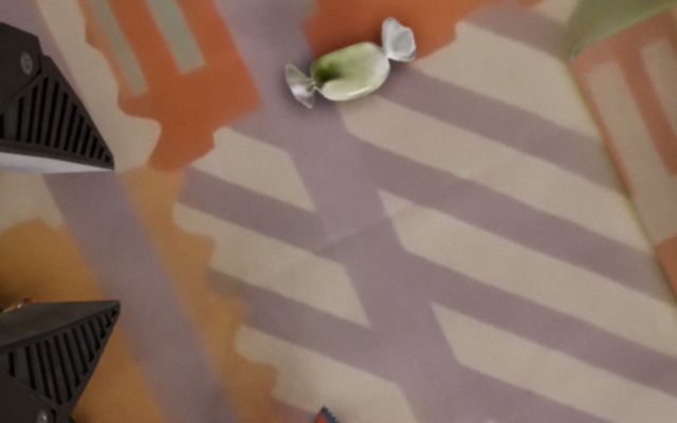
Judging by the wrist camera, the tool tip reaches alignment with the twist wrapped candy @ (352,75) by moving up.
Point (241,293) sits 7.3 cm from the gripper's fingertips.
To bring the fingertips to point (323,242), the gripper must move 7.2 cm to the right, 0.5 cm down and 5.9 cm forward.
The side-to-side move that centers the gripper on the twist wrapped candy @ (352,75) is 8.4 cm to the right.
For the TCP to aim directly at point (207,393), the required in-plane correction is 2.7 cm to the right and 6.3 cm down.
Looking down the gripper's axis, the fingertips are behind the twist wrapped candy @ (352,75) by 4.7 cm.
